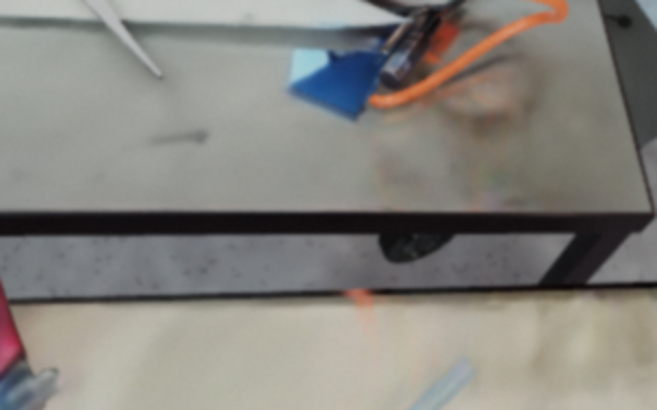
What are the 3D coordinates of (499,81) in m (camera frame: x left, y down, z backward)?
(-0.171, -0.123, -0.762)

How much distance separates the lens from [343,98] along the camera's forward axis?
73.5cm

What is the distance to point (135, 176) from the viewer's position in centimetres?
68.0

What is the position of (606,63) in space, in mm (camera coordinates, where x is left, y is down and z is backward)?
(-285, -144, -784)

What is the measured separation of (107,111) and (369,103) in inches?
9.59

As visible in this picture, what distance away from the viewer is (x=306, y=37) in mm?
772

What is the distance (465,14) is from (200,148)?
0.315 metres

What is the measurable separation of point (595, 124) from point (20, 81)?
54.6 centimetres

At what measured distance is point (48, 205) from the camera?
66.0 centimetres

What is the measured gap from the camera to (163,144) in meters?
0.699

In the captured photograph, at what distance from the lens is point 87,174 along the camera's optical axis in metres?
0.678

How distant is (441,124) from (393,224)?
113 millimetres

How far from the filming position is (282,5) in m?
0.753

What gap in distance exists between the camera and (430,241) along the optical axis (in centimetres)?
153.5

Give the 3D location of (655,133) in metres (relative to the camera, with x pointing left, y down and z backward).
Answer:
(-0.585, -0.127, -1.353)

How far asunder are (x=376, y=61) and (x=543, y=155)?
186mm

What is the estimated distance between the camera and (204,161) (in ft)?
2.272

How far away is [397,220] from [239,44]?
0.239 metres
